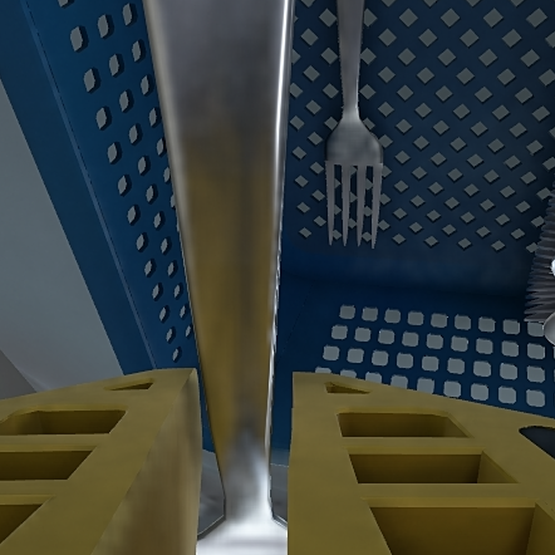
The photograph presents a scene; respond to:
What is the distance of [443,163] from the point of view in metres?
0.307

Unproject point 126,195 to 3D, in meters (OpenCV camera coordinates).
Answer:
(-0.054, -0.030, 0.245)

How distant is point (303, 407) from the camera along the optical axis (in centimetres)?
6.6

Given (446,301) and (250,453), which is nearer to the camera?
(250,453)

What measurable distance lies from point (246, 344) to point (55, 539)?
0.039 m

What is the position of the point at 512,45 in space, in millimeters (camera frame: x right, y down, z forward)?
(92, -91, 267)

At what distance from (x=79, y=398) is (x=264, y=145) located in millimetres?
32

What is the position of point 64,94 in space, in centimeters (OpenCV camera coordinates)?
(-6.4, -5.5, 20.4)

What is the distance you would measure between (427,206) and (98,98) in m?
0.168

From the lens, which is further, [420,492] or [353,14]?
[353,14]

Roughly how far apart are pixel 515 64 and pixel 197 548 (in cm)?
23.6

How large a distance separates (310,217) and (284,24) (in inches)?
11.15

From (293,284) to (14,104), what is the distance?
0.195 metres

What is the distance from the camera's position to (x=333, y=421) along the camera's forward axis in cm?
6.1

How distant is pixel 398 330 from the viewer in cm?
34.7

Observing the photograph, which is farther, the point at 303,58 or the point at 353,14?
the point at 303,58

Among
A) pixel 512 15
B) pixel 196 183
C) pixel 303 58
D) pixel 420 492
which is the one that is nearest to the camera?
pixel 420 492

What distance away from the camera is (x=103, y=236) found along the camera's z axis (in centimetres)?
23.9

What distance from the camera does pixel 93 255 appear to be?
0.247m

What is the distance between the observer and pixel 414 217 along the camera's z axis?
13.00 inches

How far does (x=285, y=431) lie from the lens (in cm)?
32.2

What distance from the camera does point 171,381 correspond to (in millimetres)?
78

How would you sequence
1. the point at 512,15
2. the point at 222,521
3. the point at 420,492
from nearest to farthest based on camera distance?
the point at 420,492
the point at 222,521
the point at 512,15
